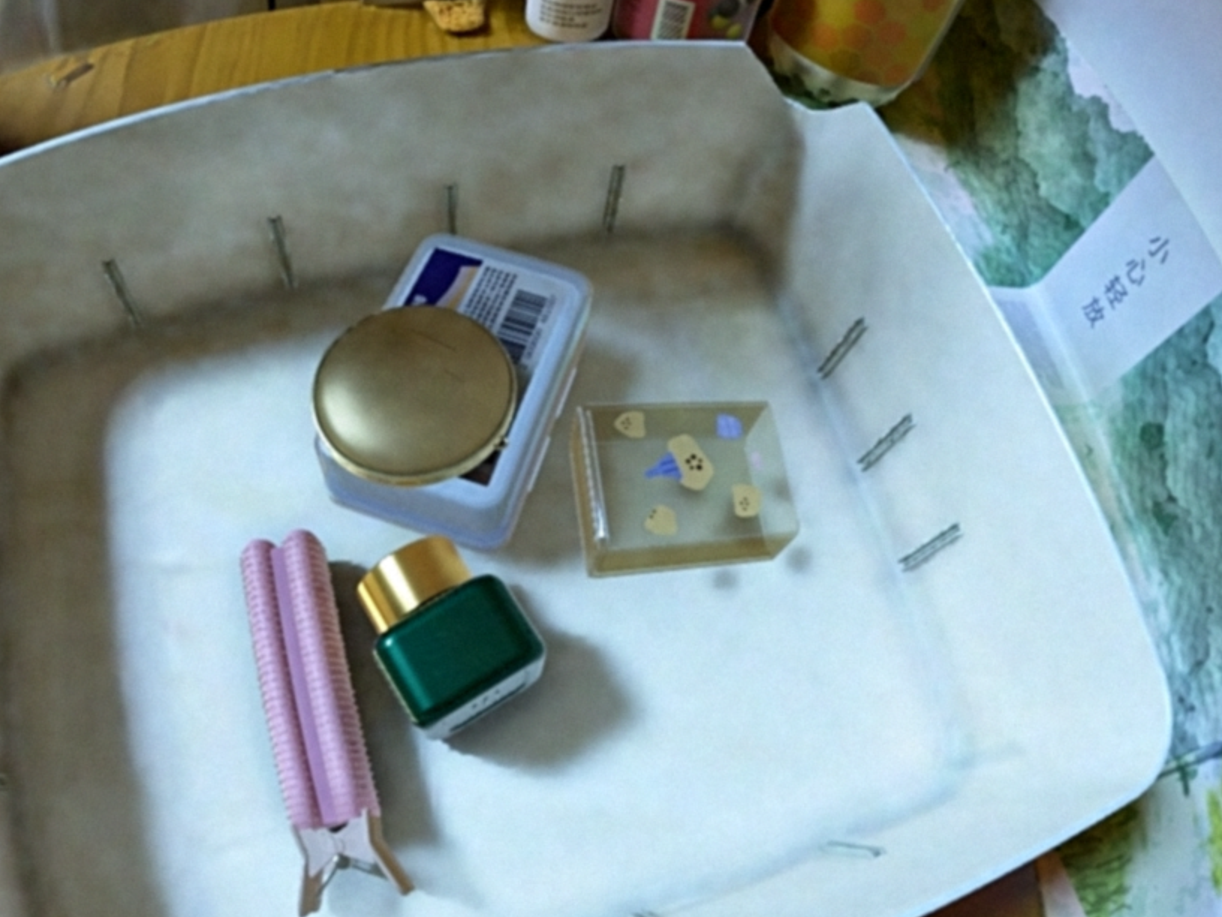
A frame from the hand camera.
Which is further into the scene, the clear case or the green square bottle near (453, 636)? The clear case.
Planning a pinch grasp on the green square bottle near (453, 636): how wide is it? Roughly 38 millimeters.
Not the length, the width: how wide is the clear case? Roughly 64 millimeters.
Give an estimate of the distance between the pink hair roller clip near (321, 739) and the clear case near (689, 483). Roughly 124 millimeters.
